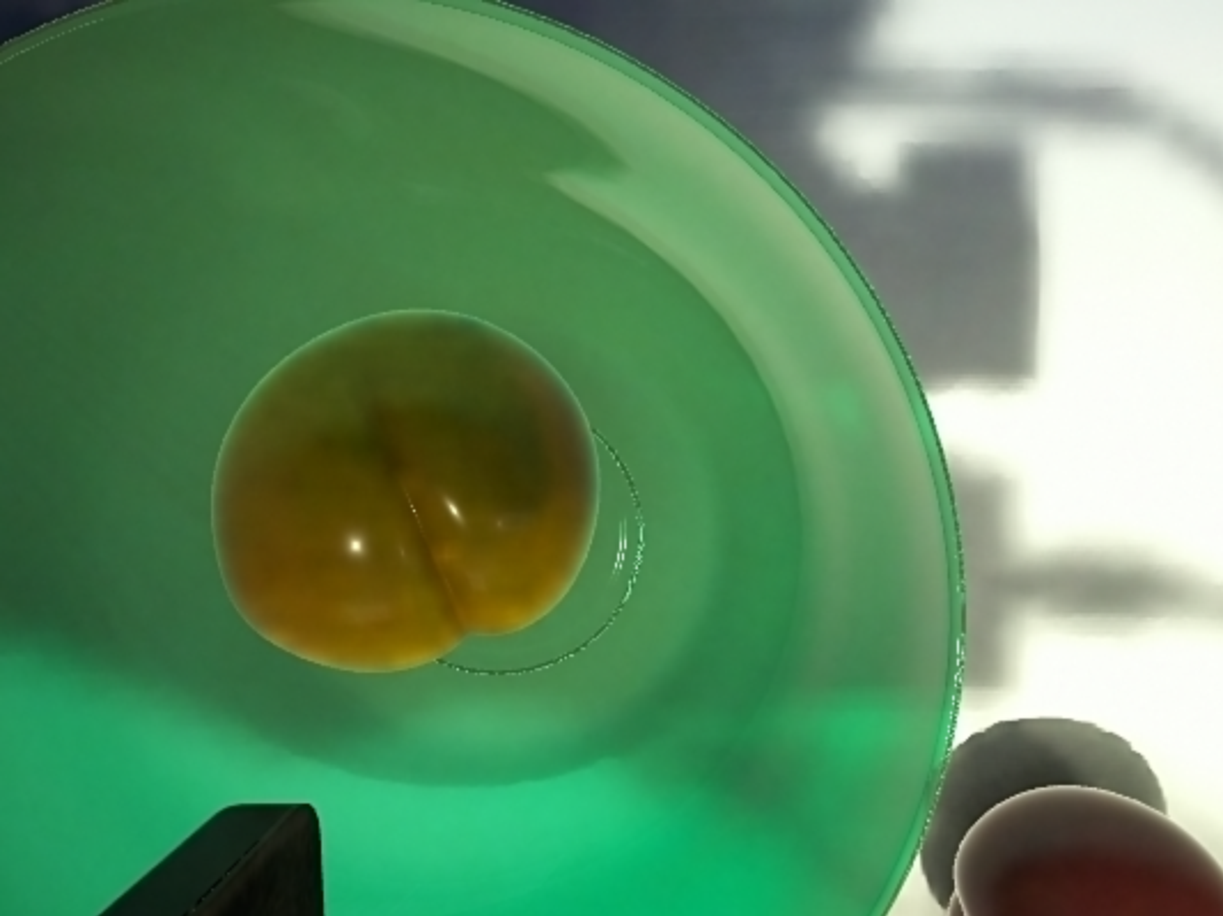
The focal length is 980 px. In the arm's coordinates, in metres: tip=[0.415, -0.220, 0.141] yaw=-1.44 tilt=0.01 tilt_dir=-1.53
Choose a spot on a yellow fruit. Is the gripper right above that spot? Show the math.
Yellow fruit: pixel (437, 515)
Spot straight below the gripper: (750, 581)
Gap right in the image ~ -0.046 m
Gap up in the image ~ 0.020 m
Image right, in the arm's axes = (cos(yaw), sin(yaw)) = (cos(-1.44), sin(-1.44)) = (0.130, -0.991)
Image up, in the arm's axes = (-sin(yaw), cos(yaw)) = (0.991, 0.130)
Move = gap right * image right + gap up * image up = -0.046 * (0.130, -0.991) + 0.020 * (0.991, 0.130) = (0.014, 0.048) m
Target = tip + move = (0.415, -0.220) + (0.014, 0.048) = (0.429, -0.172) m
Distance to move = sqrt(0.014**2 + 0.048**2) = 0.050 m
Lined up (within 0.02 m)? 0.050 >= 0.02, so no
